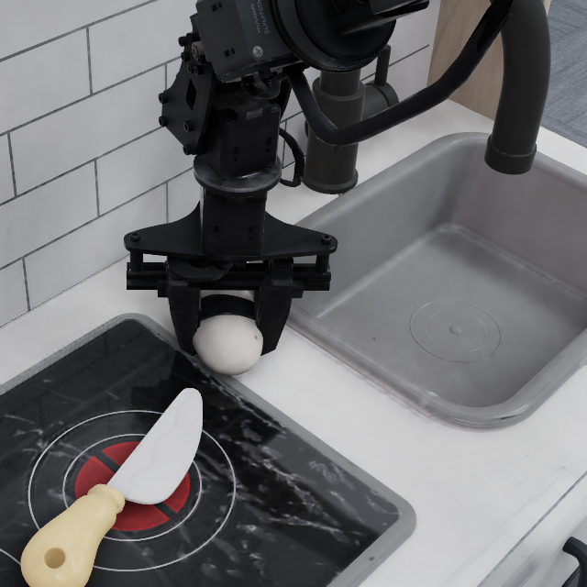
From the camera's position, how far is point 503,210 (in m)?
0.736

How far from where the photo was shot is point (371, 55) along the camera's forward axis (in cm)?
38.3

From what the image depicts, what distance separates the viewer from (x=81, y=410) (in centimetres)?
51.7

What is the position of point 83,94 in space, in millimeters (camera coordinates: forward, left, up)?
(527, 102, 96)

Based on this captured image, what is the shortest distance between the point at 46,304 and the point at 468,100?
1.130 feet

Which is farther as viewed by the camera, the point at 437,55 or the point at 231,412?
the point at 437,55

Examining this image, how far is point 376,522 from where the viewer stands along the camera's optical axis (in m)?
0.479

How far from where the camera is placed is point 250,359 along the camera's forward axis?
531mm

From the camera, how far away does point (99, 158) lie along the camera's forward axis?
55.7cm

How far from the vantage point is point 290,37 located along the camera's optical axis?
14.54 inches

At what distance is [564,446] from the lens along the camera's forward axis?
527mm

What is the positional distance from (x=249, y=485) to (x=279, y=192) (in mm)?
236

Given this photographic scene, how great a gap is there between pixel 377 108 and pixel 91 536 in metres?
0.336

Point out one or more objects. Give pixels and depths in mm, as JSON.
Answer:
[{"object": "tap lever", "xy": [389, 92], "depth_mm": 676}, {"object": "toy knife", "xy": [170, 448], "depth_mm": 495}]

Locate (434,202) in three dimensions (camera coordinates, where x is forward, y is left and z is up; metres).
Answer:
(0.737, -0.096, 0.062)

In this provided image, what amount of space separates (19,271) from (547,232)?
13.83 inches

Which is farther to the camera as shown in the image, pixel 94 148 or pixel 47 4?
pixel 94 148

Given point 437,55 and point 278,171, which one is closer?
point 278,171
